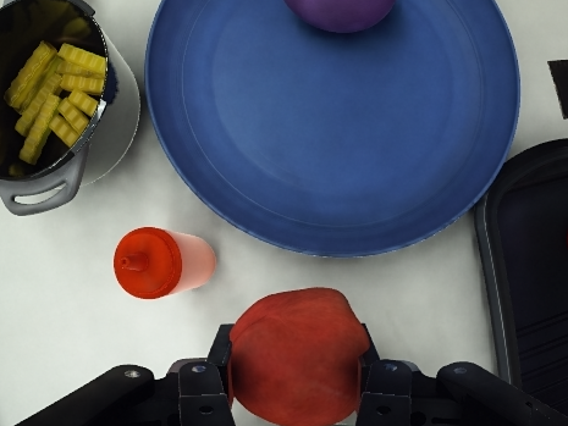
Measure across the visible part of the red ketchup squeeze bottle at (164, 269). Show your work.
Real size ≈ 3.1 cm
Opposite edges: (164, 229), (164, 296)
Size in pixels = 296 - 229 = 67 px
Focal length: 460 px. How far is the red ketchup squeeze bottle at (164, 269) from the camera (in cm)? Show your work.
Depth = focal length × real size / size in pixels = 460 × 3.1 / 67 = 21.3 cm
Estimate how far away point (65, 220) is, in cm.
29.4
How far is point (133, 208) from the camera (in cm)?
29.7
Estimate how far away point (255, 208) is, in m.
0.286
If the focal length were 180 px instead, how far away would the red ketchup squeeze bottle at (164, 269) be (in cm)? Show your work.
Depth = focal length × real size / size in pixels = 180 × 3.1 / 67 = 8.3 cm
